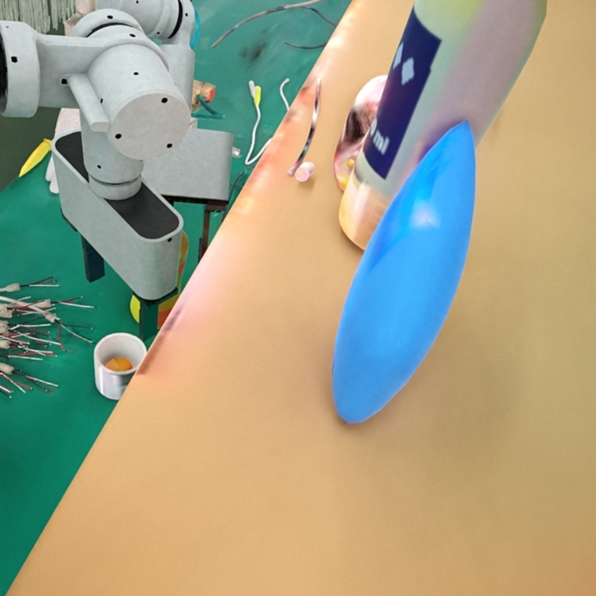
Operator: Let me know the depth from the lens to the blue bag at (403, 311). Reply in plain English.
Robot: 11.8 inches from the camera.
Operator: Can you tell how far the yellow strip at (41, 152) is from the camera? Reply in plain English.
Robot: Its depth is about 42.0 inches.
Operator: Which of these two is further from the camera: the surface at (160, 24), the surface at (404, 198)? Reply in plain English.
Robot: The surface at (160, 24) is further away.
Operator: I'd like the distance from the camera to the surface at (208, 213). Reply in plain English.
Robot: Maybe 33.7 inches.
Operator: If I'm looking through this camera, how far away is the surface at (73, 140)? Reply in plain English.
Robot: 24.4 inches or so.
